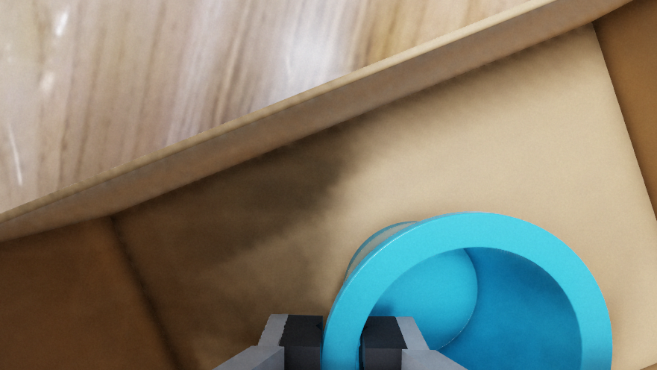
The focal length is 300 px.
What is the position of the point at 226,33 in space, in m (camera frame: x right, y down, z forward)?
(-0.039, -0.057, 0.111)

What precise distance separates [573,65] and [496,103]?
3.2cm

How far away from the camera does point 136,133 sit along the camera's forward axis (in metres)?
0.113

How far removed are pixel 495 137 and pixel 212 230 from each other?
0.114 m

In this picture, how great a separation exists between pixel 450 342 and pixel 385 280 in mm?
69

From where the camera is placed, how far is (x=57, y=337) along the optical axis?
0.079m

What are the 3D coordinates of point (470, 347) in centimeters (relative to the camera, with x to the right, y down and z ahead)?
(5.2, 5.9, 11.0)

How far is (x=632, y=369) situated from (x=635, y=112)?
103mm

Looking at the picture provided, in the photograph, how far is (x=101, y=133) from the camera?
0.113 m

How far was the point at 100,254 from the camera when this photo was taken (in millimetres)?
102

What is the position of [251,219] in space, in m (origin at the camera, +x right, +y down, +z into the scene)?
(-0.029, 0.013, 0.114)

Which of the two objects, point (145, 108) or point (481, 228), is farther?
point (145, 108)

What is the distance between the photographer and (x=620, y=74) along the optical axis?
110 mm

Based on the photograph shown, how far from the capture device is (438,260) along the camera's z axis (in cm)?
11.5

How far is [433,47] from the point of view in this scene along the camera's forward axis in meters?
0.053

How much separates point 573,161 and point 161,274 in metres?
0.165

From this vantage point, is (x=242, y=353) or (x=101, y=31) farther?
(x=101, y=31)

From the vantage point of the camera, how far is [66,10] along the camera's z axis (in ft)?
0.358

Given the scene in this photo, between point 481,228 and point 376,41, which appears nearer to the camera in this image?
point 481,228

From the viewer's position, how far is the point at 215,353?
0.118 m

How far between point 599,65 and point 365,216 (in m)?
0.106
